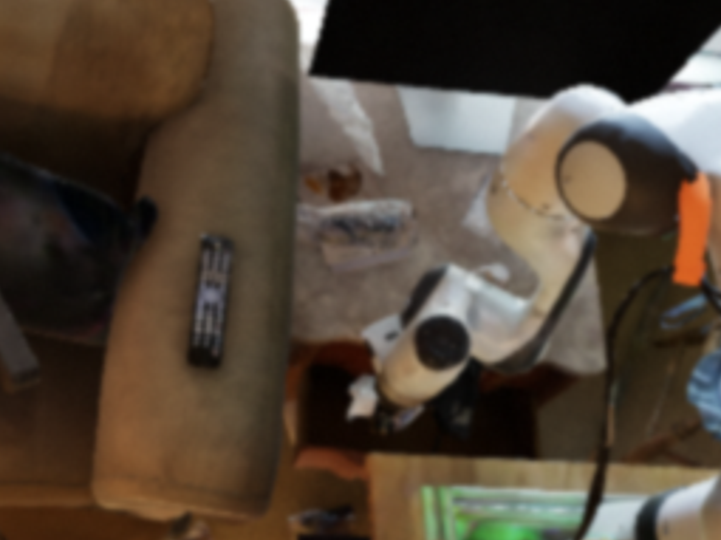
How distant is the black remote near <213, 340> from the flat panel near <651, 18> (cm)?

84.3

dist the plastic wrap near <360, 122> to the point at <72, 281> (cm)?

63.1

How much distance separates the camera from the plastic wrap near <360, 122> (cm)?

150.2

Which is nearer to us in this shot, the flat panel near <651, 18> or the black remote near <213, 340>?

black remote

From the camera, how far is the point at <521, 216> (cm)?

90.3

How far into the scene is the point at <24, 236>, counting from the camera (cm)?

110.6

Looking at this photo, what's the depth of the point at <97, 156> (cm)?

132.4

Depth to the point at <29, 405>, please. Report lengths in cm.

128.7

